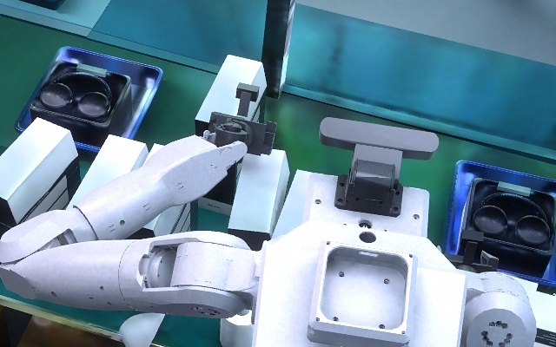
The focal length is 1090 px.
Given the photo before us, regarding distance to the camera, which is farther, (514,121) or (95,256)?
(514,121)

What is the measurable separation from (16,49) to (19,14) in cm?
13.4

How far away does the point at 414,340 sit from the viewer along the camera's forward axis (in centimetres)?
139.1

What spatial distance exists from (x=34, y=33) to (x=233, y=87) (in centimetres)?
78.0

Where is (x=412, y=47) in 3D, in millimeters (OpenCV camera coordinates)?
(373, -351, 3023)

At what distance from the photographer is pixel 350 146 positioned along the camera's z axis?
1.605 m

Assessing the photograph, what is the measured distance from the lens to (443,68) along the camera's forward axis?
9.763ft

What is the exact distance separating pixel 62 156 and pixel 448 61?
1.182m

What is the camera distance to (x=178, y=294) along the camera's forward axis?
1620 millimetres

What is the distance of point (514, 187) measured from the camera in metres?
2.548

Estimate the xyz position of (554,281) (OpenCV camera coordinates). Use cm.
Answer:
(62.4, 24.4, 245.6)

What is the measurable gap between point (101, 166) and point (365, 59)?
3.214 feet

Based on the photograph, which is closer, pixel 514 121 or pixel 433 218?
pixel 433 218

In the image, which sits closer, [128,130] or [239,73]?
[239,73]

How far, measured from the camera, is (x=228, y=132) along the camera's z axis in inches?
80.67

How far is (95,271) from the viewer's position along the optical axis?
67.71 inches

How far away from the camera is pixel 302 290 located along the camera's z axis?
1419 mm
